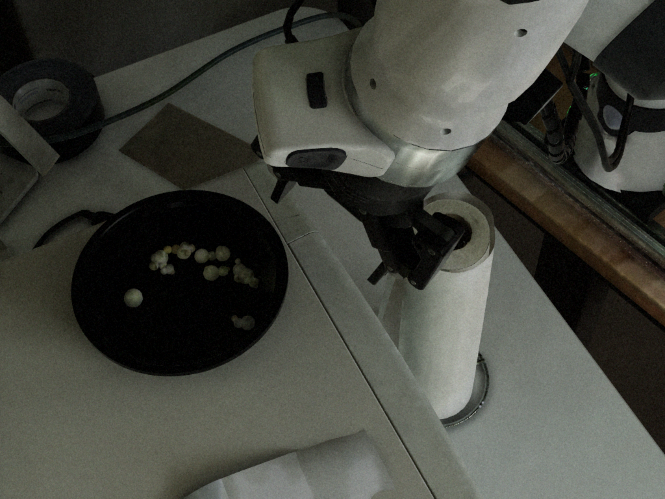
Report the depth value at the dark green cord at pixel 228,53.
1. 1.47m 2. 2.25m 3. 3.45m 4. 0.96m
1. 1.47m
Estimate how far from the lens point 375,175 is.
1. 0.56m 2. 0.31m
1. 0.56m
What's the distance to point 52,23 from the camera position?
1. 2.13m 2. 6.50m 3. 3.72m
1. 2.13m
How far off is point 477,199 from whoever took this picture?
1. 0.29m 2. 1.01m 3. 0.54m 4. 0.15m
2. 1.01m
